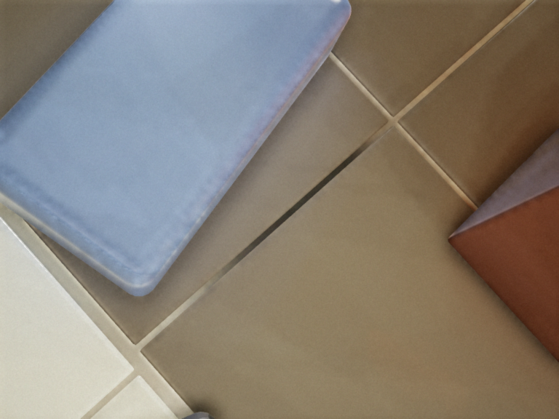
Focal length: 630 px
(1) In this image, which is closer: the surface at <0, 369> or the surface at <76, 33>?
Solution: surface at <0, 369>
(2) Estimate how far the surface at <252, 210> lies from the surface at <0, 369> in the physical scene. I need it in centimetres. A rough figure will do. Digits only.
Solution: 12
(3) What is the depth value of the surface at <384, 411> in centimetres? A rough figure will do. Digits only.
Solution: 27
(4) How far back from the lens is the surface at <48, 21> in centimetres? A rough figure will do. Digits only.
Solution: 28
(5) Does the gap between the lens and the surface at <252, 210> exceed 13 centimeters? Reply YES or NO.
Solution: YES
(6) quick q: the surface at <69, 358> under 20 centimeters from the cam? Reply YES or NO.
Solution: NO
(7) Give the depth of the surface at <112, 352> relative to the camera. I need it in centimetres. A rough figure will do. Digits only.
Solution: 25
